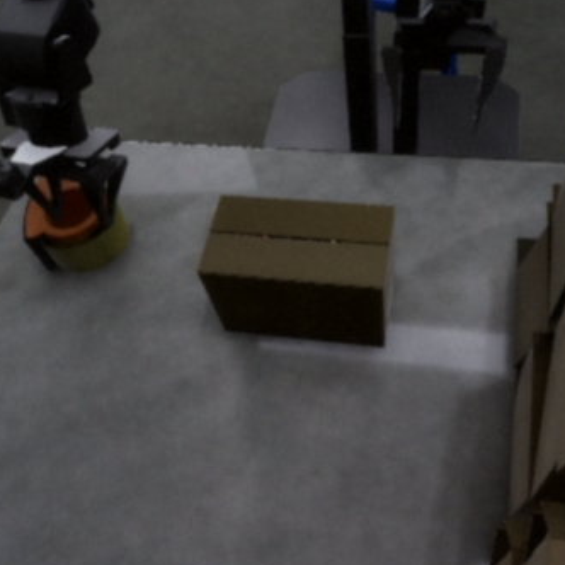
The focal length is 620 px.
please estimate depth for the point at (92, 322)
a. 0.721 m b. 1.369 m c. 2.598 m
-> a
Tell me the distance between the camera and the brown cardboard box at (332, 303).
a. 1.663 m b. 0.350 m c. 0.588 m d. 0.989 m
-> c
Compared with the point at (159, 351), is the point at (308, 514) farther from the camera?
a. No b. Yes
-> a
Could you estimate how far the point at (230, 405) is from the camera?
a. 1.174 m b. 2.166 m c. 0.636 m d. 3.996 m
-> c
Which has the larger distance to the camera, the point at (130, 349) or the point at (354, 46)?
a. the point at (130, 349) b. the point at (354, 46)
-> b
What's the 3D distance the point at (230, 405) to the brown cardboard box at (332, 303)?
a. 0.156 m b. 0.274 m c. 0.482 m d. 0.848 m
-> a
Work out how far the point at (354, 46) is from the point at (159, 351).
a. 2.663 m b. 4.981 m c. 1.424 m d. 0.761 m
-> d
